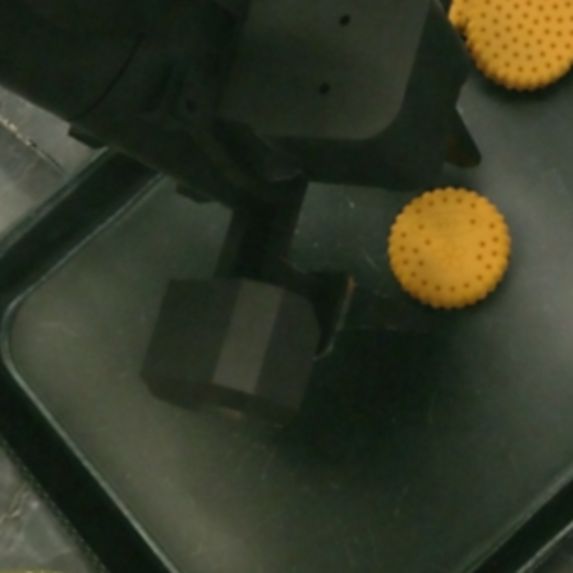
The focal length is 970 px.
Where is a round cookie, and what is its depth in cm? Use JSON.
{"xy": [470, 245], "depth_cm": 38.1}
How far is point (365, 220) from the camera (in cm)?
39.7
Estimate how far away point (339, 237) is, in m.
0.398
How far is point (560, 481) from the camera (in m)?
0.370
